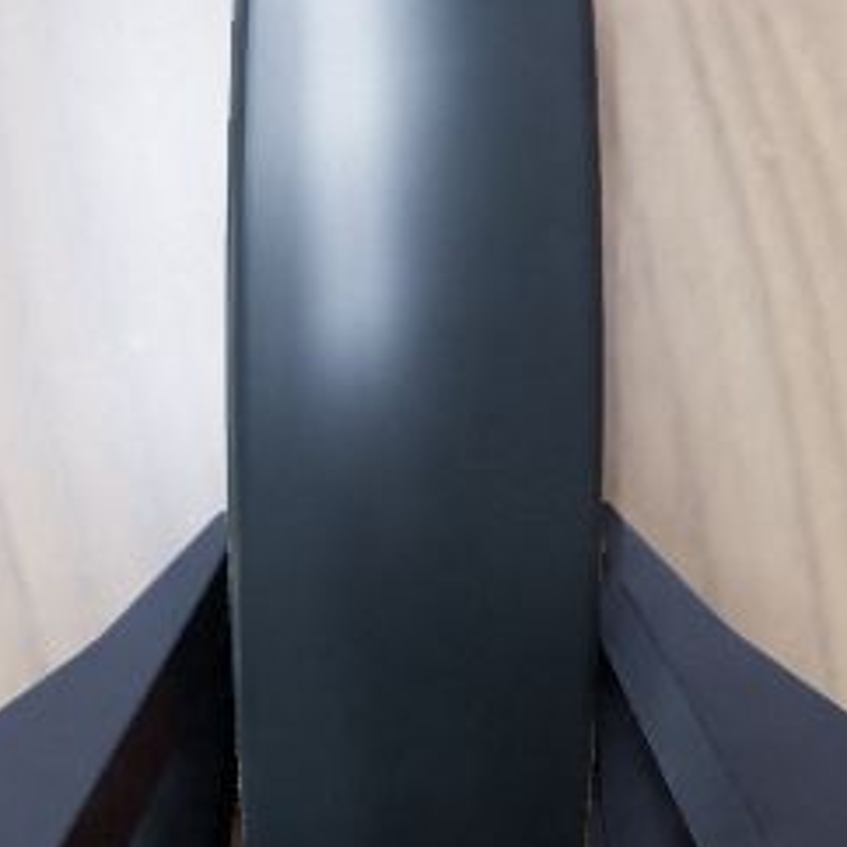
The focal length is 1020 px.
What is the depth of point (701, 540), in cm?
12.5
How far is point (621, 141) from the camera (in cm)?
13.1
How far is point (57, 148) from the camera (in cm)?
13.1
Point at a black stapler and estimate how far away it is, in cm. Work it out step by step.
Position in the image: (386, 540)
Opposite edges: (206, 252), (602, 252)
Size in pixels = 602 − 206 = 396 px
Physical size ≈ 3.0 cm
Distance = focal length × physical size / size in pixels = 1020 × 3.0 / 396 = 7.7 cm
